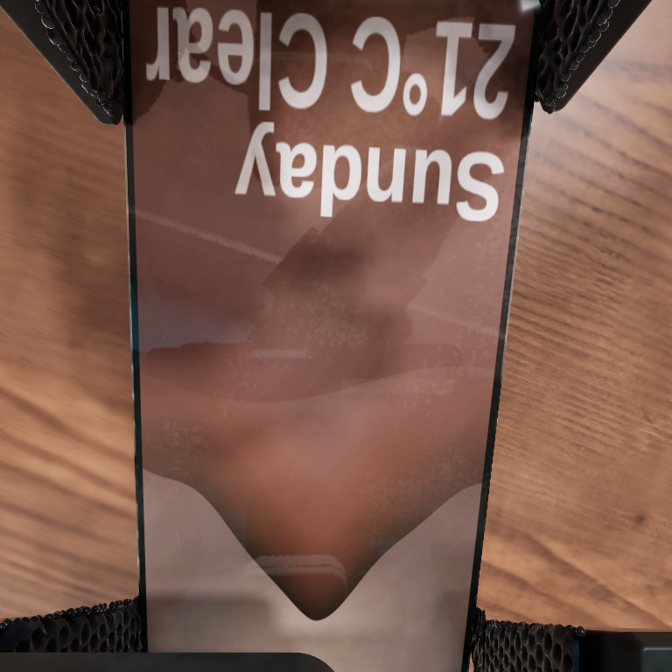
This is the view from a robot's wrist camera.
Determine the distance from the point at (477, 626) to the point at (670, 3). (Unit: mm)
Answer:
The distance separating the point at (477, 626) and the point at (670, 3) is roughly 227 millimetres.
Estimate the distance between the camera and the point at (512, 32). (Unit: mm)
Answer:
Measured from the camera, the point at (512, 32) is 104 millimetres away.
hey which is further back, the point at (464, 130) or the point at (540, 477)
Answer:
Of the point at (464, 130) and the point at (540, 477), the camera is farther from the point at (540, 477).
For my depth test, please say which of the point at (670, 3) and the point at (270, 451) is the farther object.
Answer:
When the point at (670, 3) and the point at (270, 451) are compared by camera distance, the farther is the point at (670, 3).
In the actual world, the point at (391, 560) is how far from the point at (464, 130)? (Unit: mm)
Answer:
As the crow flies, the point at (391, 560) to the point at (464, 130) is 92 millimetres.
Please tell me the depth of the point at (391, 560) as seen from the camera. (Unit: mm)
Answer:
The camera sees the point at (391, 560) at a depth of 128 millimetres.
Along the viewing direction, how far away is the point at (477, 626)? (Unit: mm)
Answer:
The point at (477, 626) appears at a camera distance of 135 millimetres.
